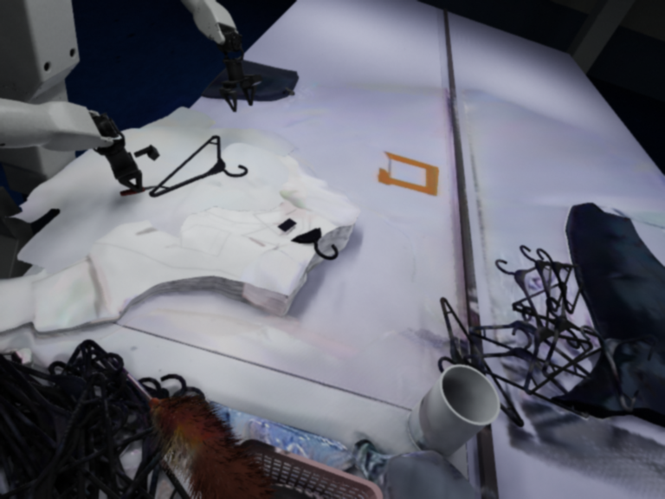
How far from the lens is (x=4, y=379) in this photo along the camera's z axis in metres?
0.921

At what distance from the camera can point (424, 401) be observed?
42.39 inches

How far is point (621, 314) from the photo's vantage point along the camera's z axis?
1642mm

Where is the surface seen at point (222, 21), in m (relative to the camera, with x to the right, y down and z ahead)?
(-0.366, -0.762, 1.439)

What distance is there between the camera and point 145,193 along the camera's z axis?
53.85 inches

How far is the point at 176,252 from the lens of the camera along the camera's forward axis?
1243 mm

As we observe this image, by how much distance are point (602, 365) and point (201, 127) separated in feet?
5.856

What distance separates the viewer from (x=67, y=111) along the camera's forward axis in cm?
103.5

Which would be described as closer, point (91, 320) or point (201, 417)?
point (201, 417)

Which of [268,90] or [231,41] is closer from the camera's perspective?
[231,41]

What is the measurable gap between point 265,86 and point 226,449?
1.850 m

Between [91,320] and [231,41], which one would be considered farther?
[231,41]

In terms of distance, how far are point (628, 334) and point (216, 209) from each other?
1535 millimetres

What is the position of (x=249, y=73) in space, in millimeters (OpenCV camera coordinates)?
(-440, -937, 2293)

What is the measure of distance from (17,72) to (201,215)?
24.32 inches

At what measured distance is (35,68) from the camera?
3.859 ft

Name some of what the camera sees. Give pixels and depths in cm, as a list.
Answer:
- black hanger [220, 165]: 149.2 cm
- white tub [443, 424]: 100.7 cm
- black hangers [73, 383]: 92.9 cm
- white cloth [261, 257]: 124.8 cm

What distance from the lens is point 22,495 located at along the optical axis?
812 mm
